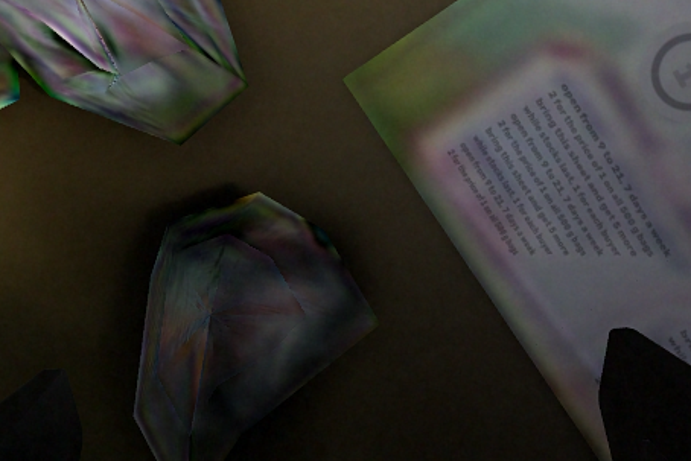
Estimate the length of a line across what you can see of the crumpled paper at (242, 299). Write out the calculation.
Real span ≈ 4.8 cm
Opposite edges: (135, 393), (324, 229)
Span in pixels = √((324 - 135)² + (393 - 229)²) = 250 px
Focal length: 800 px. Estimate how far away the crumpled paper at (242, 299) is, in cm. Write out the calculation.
Distance from the camera = focal length · real span / span in pixels = 800 · 4.8 / 250 = 15.4 cm
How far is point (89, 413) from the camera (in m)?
0.17
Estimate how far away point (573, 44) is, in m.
0.16
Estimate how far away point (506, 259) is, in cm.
16.8
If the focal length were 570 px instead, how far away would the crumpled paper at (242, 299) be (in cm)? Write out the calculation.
Distance from the camera = focal length · real span / span in pixels = 570 · 4.8 / 250 = 10.9 cm
